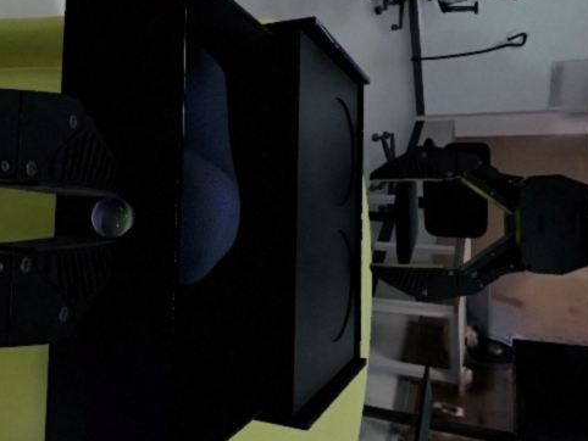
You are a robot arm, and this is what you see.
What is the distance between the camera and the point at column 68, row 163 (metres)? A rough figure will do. 0.15
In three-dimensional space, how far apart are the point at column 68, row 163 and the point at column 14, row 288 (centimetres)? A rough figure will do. 4
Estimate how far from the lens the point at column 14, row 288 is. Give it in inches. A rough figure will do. 5
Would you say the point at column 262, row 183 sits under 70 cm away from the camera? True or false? true
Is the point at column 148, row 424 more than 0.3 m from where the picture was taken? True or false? false
